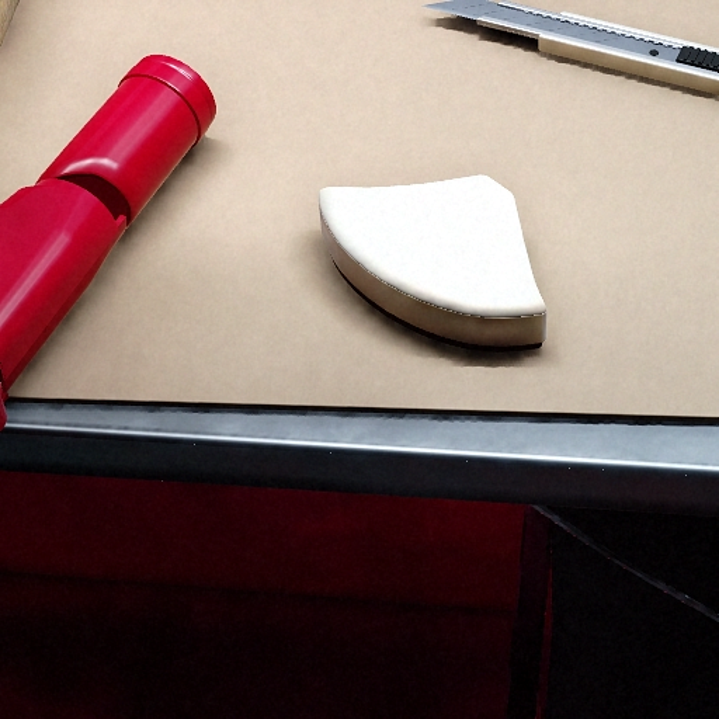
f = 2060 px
* **the craft knife at 563,40 distance to camera (metres):** 0.584
* **camera range to the spot at 212,521 (metres):** 1.374
* **d(the white fan shaped block at 455,289, the craft knife at 563,40) (metres):** 0.107
* **the white fan shaped block at 455,289 distance from viewpoint (metres):** 0.514
* **the spot at 117,339 depth (metres):** 0.529
* **depth excess of the spot at 326,694 over the spot at 591,319 (metres):** 0.849
* **estimated depth of the spot at 348,489 (metres):** 0.516
